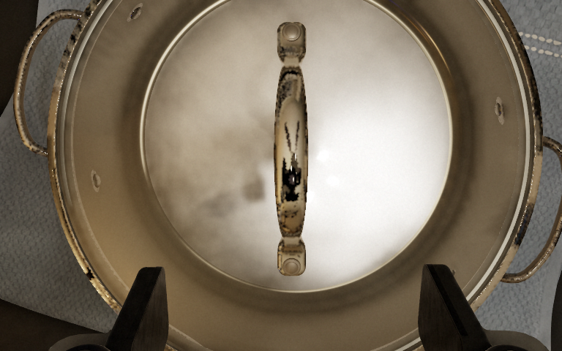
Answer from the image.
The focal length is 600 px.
[INFO] horizontal and vertical gripper correction for the silver pot seen at (20, 101): Left: 0.148 m / up: 0.013 m.
[INFO] hand-frame displacement to pixel (20, 121): Left: 0.148 m / up: 0.002 m / forward: 0.175 m.
[INFO] claw tip to pixel (15, 127) distance: 0.327 m.
[INFO] move to pixel (12, 85) in tool frame: Left: 0.196 m / up: 0.002 m / forward: 0.278 m.
[INFO] fingertip plane to the silver pot seen at (20, 101): 0.179 m.
